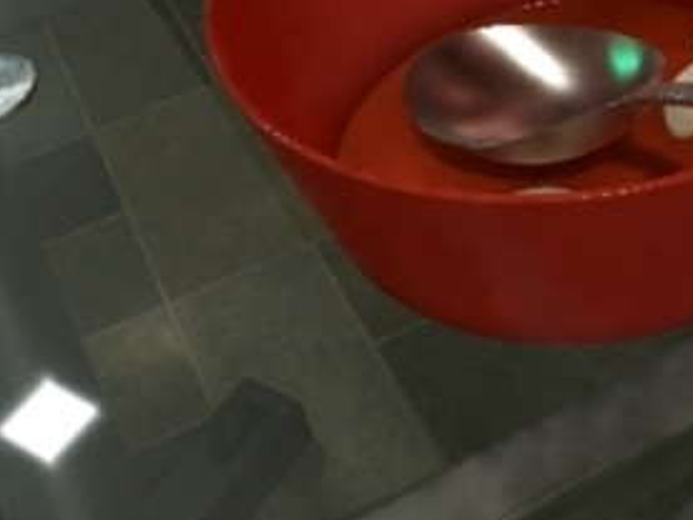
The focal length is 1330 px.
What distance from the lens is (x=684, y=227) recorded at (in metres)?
0.18

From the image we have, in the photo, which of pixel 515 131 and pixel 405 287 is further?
pixel 515 131

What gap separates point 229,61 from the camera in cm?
21.8

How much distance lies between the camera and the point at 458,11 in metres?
0.28

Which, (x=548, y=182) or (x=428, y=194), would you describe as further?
(x=548, y=182)

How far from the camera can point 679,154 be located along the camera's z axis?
0.24 metres

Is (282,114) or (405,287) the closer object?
(405,287)

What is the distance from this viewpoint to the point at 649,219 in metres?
0.18

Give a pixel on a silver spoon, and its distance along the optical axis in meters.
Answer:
(480,96), 0.262 meters

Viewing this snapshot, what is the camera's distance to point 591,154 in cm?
24.7

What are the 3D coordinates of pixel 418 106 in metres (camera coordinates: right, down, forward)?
(0.014, -0.030, 0.257)

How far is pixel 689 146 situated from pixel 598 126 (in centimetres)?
3.3

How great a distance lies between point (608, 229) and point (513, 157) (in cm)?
4.9

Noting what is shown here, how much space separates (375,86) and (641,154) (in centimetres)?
5.8

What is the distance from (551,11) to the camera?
10.97 inches

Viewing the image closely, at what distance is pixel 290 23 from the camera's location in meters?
0.25

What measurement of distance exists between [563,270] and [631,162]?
58mm

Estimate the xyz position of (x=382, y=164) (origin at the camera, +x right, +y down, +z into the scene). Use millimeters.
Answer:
(7, -18, 256)
